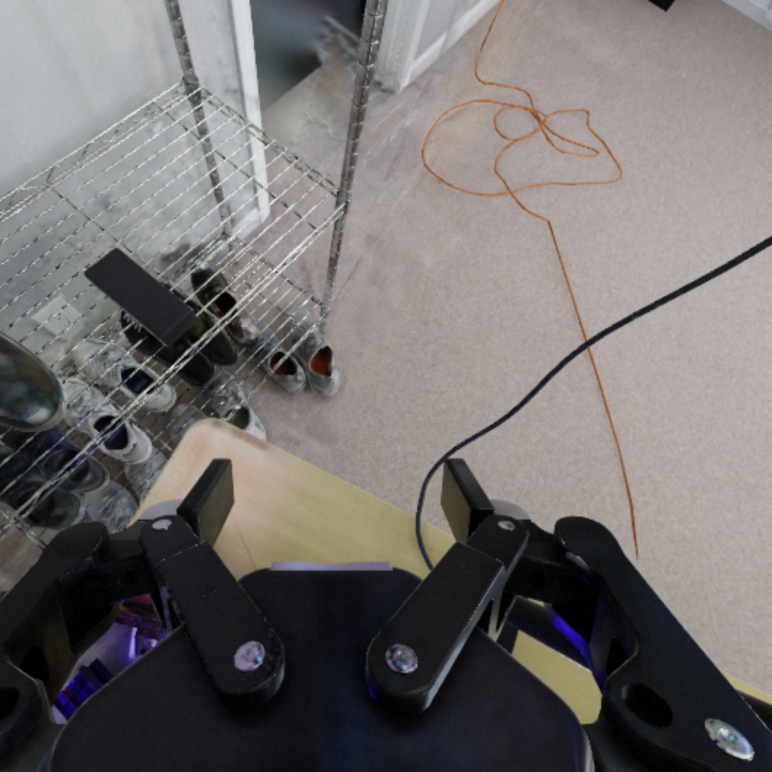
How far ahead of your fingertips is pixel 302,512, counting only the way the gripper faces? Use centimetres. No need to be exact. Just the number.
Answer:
15
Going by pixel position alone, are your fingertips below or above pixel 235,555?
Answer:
above
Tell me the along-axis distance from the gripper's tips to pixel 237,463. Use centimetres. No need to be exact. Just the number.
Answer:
17
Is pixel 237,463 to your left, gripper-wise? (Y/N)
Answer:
Y
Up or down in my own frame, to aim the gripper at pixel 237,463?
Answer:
down
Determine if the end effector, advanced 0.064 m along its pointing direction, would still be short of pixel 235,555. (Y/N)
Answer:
Y
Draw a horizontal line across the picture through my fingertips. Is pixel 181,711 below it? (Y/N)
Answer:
Y
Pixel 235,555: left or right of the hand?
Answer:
left
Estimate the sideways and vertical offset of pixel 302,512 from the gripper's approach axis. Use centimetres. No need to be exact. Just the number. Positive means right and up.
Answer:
[-4, -13]
